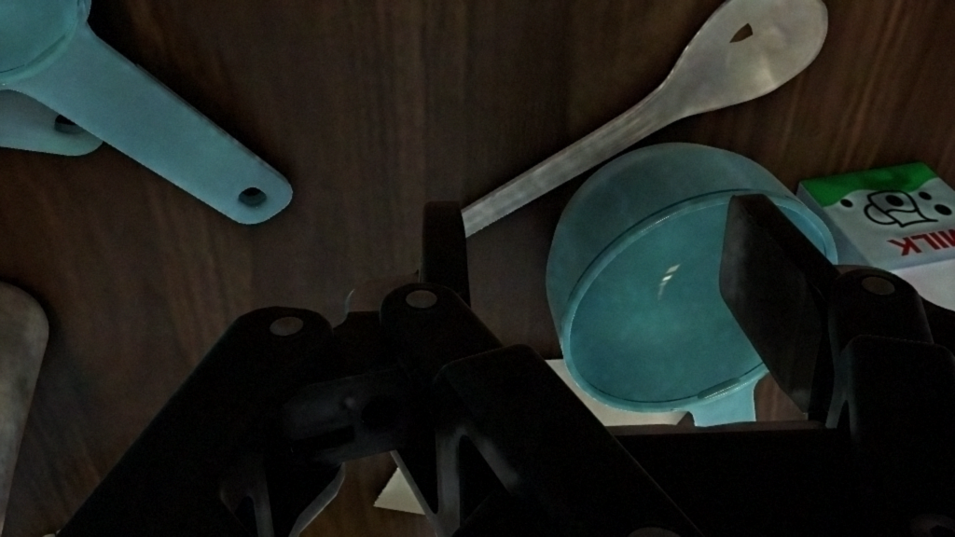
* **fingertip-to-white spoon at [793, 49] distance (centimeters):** 15
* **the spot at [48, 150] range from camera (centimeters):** 24
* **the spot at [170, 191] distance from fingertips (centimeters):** 15
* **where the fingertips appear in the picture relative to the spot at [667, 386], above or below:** above
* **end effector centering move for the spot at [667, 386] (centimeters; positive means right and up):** (+5, -11)
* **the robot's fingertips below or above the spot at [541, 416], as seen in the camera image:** above
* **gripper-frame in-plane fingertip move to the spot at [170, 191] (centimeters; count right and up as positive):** (-11, -3)
